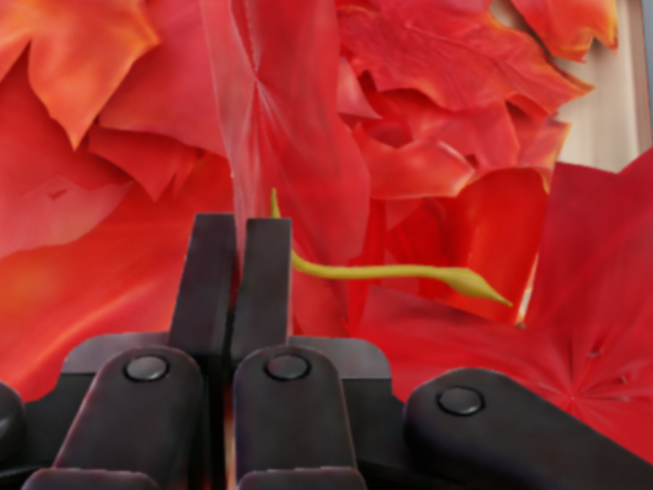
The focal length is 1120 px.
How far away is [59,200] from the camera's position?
1.120 feet

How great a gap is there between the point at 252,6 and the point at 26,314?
6.64 inches

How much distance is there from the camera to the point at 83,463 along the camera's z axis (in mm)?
109

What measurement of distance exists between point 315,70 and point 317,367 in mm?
114

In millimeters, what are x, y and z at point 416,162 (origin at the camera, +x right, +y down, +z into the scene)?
(26, -24, 320)

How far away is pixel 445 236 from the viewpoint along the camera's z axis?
387 millimetres

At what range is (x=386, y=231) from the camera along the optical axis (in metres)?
0.366

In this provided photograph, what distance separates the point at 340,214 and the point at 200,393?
10.3 centimetres

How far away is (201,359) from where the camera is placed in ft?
0.432

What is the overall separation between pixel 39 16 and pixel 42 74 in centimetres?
1.9

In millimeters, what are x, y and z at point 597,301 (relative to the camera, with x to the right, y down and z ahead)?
(53, 11, 220)

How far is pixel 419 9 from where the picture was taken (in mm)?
443

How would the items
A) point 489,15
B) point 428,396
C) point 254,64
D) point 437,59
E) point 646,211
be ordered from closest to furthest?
point 428,396
point 254,64
point 646,211
point 437,59
point 489,15

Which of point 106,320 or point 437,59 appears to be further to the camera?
point 437,59

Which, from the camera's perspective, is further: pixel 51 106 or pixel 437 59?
pixel 437 59

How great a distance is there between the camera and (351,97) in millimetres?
342

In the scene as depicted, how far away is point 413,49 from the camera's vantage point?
42.1 cm
